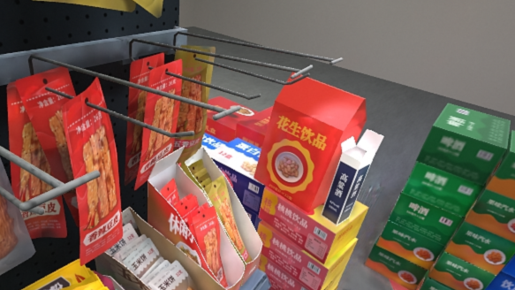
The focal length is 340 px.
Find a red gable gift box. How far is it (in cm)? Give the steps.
Position in the image: (313, 152)
Endpoints: (280, 195), (332, 86)
Apparent size = √((332 − 280)² + (195 − 86)²) = 121 px
Real size ≈ 36.8 cm
Depth = focal length × real size / apparent size = 340 × 36.8 / 121 = 103.4 cm
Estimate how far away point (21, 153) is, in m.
0.41
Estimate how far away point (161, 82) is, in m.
0.48
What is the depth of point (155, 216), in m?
0.61
